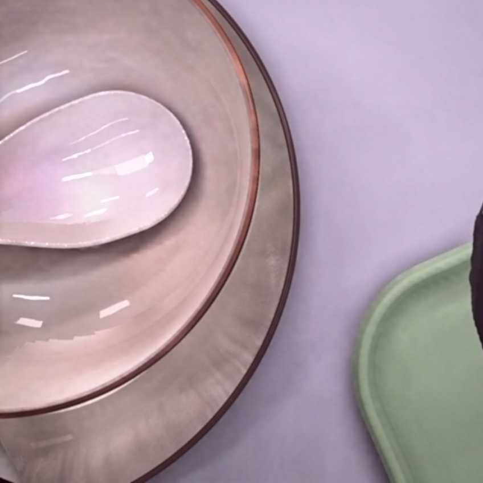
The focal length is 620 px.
How far forward along the tool axis does the white soup spoon sit relative to the gripper's fingertips? Give it in mm. 94 mm
Is the surface at (183, 173) positioned less than 200 mm from the arm's fingertips? yes
I want to know how far the surface at (151, 465) is from the camera. Give it in mm. 176 mm
In the left-right direction, how far is the white soup spoon from the fingers? Give it in mm. left by 54 mm
What move in the plane at right angles to the fingers makes the tool tip face the surface at (151, 465) head-on? Give it in mm. left by 31 mm; down by 93 mm
